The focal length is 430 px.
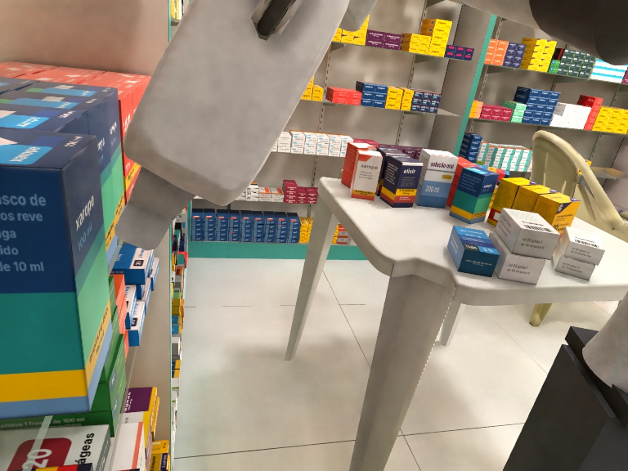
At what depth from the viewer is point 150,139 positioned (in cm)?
10.9

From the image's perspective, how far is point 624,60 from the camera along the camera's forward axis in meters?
0.18

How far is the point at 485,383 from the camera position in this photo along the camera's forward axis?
1.65m

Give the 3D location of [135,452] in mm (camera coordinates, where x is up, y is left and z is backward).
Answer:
(-295, 243, -582)

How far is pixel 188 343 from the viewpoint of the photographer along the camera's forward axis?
162.5cm

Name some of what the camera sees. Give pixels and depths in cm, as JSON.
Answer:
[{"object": "blue green box", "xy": [482, 188], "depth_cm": 102.2}, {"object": "wide white box", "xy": [518, 226], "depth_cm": 77.6}]

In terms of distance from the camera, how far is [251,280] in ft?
6.91

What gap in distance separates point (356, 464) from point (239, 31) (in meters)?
1.05

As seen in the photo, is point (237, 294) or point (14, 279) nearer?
point (14, 279)

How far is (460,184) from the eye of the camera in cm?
106.2

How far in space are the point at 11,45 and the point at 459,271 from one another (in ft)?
2.57

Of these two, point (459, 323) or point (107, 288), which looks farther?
point (459, 323)

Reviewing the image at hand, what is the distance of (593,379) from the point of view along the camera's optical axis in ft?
1.87

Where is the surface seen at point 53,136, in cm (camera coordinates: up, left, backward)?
(4.8, 12.7, -20.9)

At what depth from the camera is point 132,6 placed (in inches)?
22.52

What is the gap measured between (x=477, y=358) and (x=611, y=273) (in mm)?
975

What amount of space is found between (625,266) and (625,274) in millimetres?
56
